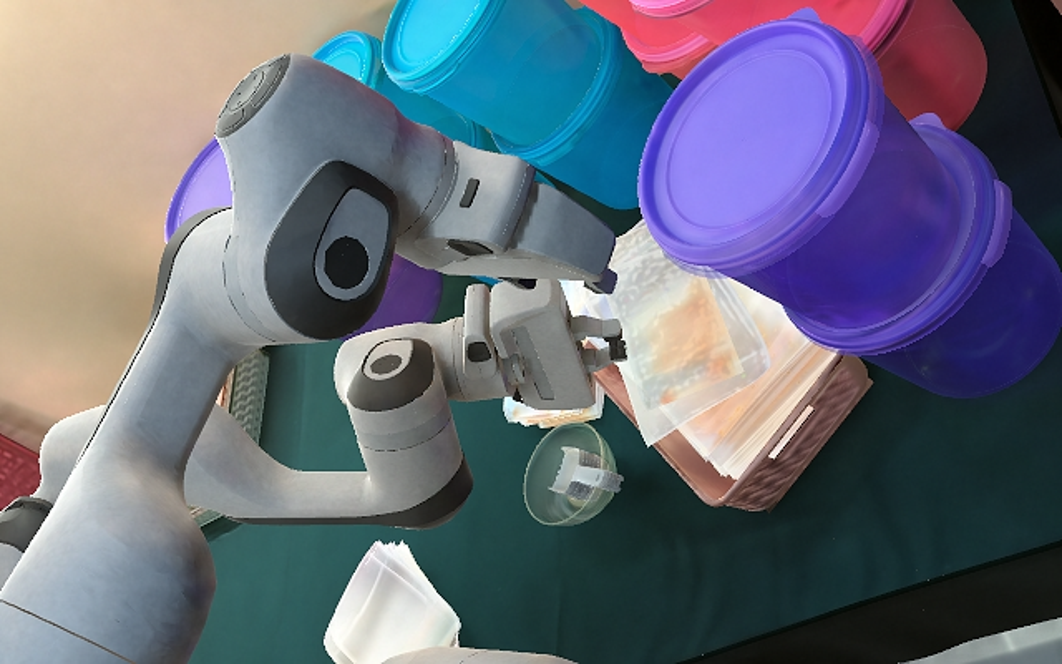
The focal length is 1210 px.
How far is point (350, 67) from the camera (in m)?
1.511
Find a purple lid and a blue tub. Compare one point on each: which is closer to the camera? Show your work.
Purple lid: at (697, 181), depth ≈ 95.7 cm
Blue tub: at (548, 73), depth ≈ 139.3 cm
Depths: 95.7 < 139.3
Closer to the camera: purple lid
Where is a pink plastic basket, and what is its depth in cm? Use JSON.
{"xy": [840, 392], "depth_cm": 117.5}
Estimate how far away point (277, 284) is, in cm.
73.1
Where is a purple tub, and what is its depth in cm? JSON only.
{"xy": [853, 259], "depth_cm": 92.0}
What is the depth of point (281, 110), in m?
0.737
